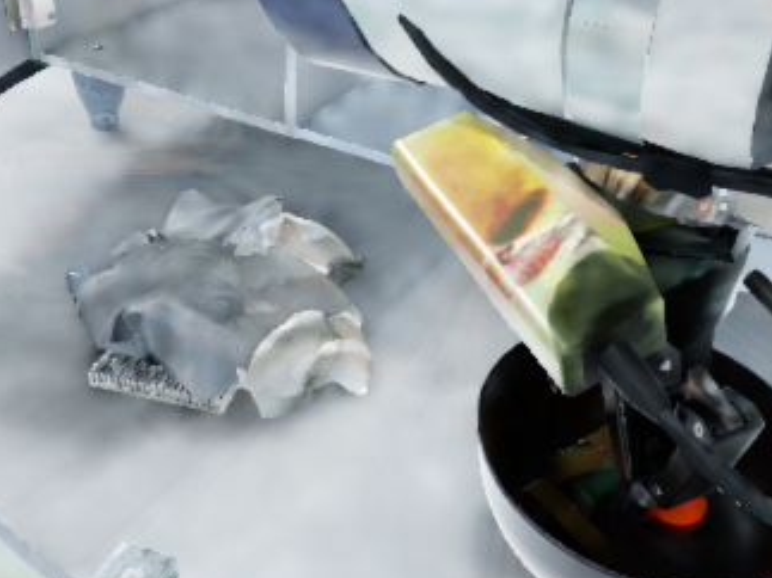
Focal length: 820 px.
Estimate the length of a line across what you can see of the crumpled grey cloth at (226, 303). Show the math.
Actual span ≈ 18.6 cm
Edges: (69, 290), (360, 314)
Span in pixels = √((360 − 69)² + (314 − 290)²) = 292 px
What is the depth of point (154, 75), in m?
0.677
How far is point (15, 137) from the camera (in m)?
0.706
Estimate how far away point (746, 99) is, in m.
0.176
